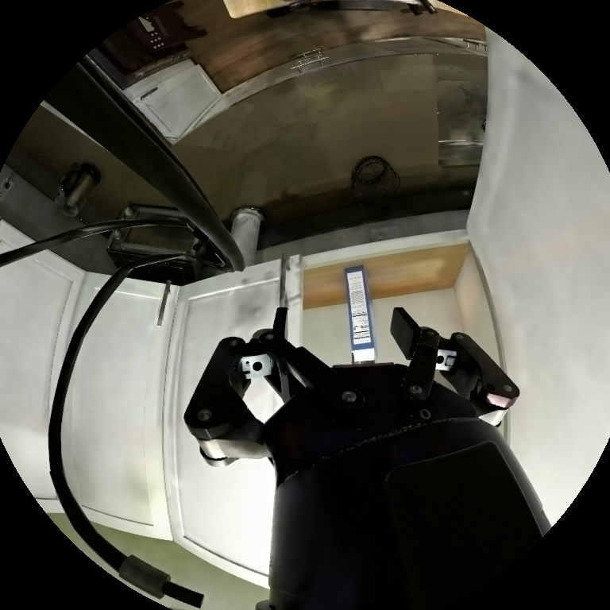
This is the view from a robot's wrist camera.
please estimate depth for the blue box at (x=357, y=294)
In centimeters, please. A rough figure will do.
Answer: 55 cm
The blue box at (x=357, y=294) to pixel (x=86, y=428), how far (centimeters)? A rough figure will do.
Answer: 95 cm
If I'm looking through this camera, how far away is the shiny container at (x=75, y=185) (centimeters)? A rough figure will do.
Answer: 50 cm
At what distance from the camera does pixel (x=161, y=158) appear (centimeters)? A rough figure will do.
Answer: 2 cm
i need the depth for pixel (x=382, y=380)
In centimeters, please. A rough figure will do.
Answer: 9 cm
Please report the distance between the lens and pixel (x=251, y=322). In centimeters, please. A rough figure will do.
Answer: 56 cm
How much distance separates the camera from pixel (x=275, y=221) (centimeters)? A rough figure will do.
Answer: 105 cm
